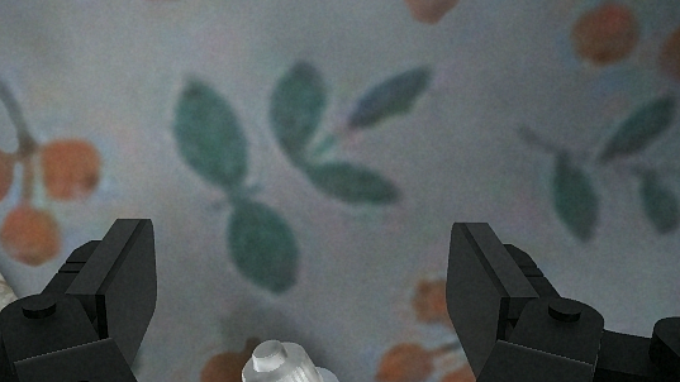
In this picture, how far from the camera is the spot at (508, 175)? 9.3 inches
Tell me how far it is between the spot at (215, 310) and the spot at (556, 80). 5.6 inches
Please tell me the depth of the spot at (242, 37) as seen from the camera. 8.6 inches
What depth does the camera see the spot at (556, 80) at? 8.9 inches
What's the 3D distance the spot at (508, 175) to the spot at (185, 15)? 4.7 inches
hey which is further back, the spot at (215, 310) or the spot at (207, 4) The spot at (215, 310)
What depth does the camera see the spot at (185, 15) at? 8.4 inches
